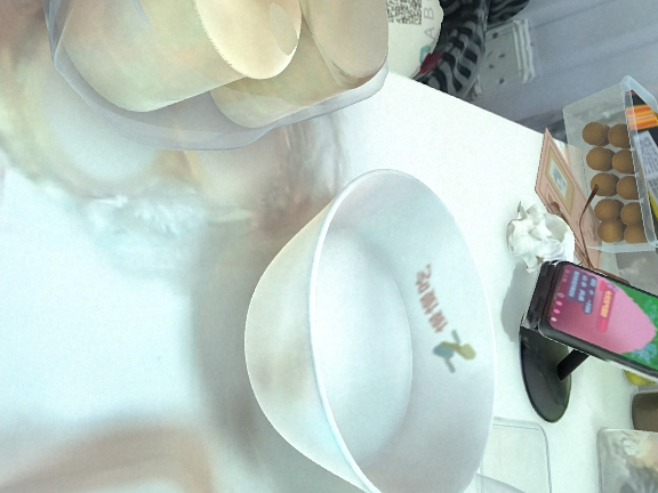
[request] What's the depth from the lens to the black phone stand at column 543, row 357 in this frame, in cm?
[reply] The camera is 59.4 cm from the black phone stand at column 543, row 357.
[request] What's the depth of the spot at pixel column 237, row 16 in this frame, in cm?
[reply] The camera is 27.5 cm from the spot at pixel column 237, row 16.
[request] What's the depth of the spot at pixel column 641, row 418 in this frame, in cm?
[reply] The camera is 75.4 cm from the spot at pixel column 641, row 418.
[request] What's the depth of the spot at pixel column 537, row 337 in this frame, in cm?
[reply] The camera is 59.4 cm from the spot at pixel column 537, row 337.
